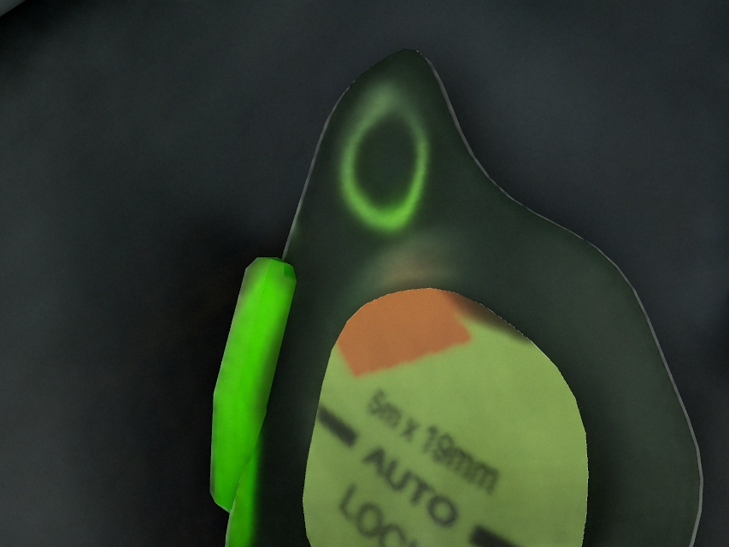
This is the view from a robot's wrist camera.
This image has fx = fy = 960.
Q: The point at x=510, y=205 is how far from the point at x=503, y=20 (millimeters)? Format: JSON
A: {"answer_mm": 69}
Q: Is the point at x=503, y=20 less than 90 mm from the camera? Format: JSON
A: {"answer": false}
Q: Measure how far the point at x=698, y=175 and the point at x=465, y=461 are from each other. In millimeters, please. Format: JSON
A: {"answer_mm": 86}
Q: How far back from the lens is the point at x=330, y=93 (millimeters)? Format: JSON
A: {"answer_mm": 192}
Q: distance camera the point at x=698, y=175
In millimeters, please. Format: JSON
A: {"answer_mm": 183}
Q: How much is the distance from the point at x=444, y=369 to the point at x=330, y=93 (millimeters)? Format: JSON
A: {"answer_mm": 79}
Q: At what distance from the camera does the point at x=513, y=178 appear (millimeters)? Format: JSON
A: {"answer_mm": 185}
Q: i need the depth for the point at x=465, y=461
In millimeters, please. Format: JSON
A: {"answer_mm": 129}
